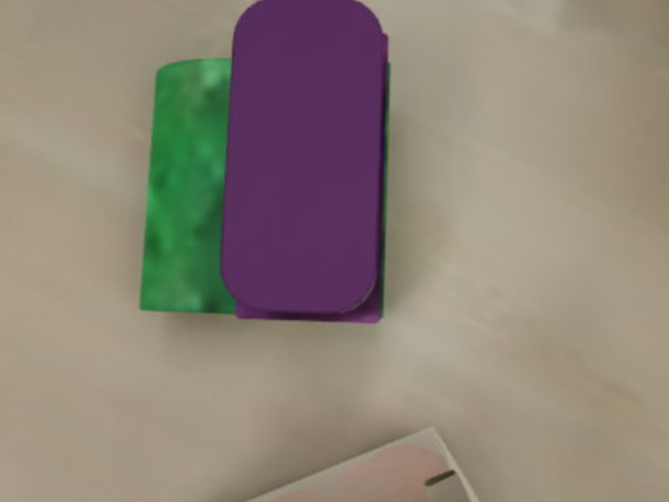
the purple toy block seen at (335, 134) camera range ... 13 cm
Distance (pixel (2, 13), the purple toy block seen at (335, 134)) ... 14 cm
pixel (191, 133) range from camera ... 17 cm
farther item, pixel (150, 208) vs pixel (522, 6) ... pixel (522, 6)
